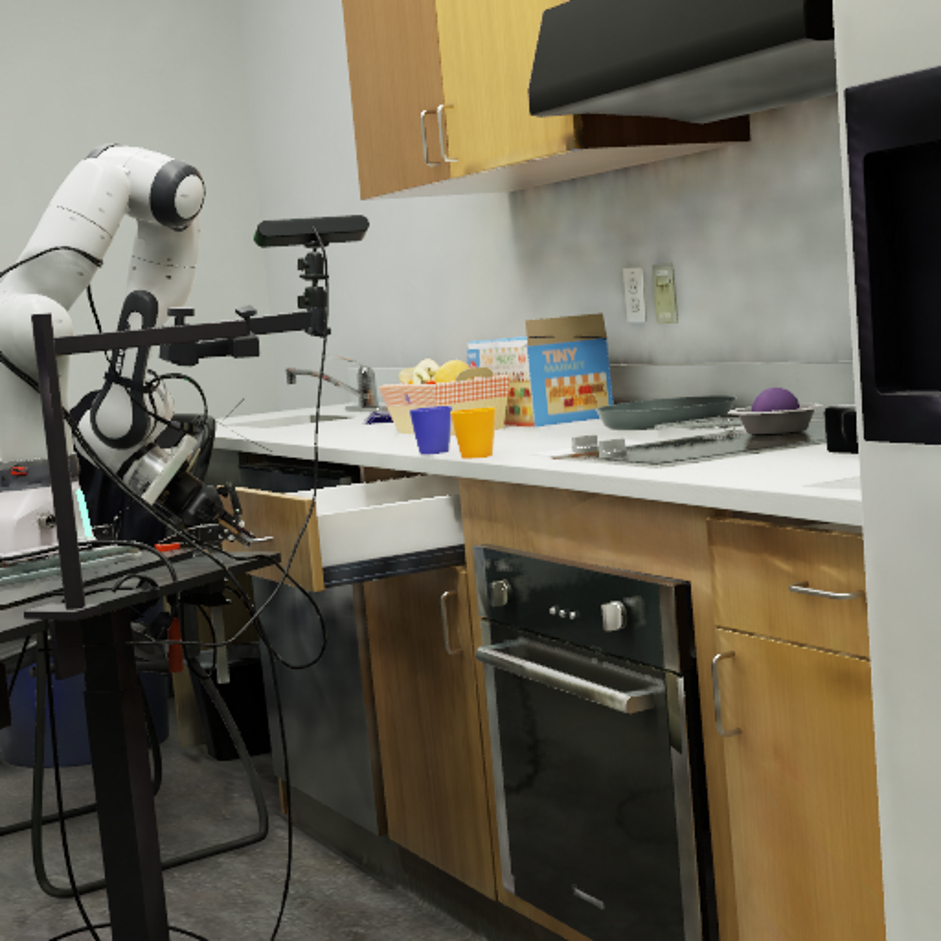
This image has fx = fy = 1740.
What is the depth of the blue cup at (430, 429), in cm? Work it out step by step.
Real span: about 8.3 cm
Edges: (430, 406), (430, 453)
Apparent span = 453 - 406 = 47 px
Depth = focal length * real span / apparent span = 1740 * 8.3 / 47 = 307.3 cm
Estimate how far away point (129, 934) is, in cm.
281.3
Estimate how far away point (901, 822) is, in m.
1.671
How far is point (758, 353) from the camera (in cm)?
315.4
